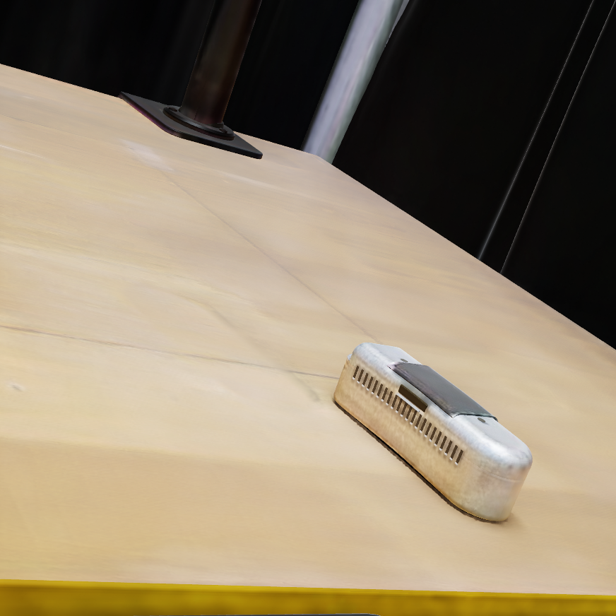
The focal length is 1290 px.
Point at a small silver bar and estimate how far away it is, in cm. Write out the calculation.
Position in the image: (405, 416)
Opposite edges: (405, 462), (465, 393)
Span in pixels = √((465 - 405)² + (462 - 393)²) = 91 px
True span ≈ 3.1 cm
Depth = focal length · true span / span in pixels = 1290 · 3.1 / 91 = 43.9 cm
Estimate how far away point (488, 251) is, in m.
0.893
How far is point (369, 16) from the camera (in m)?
1.014
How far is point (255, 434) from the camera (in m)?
0.395
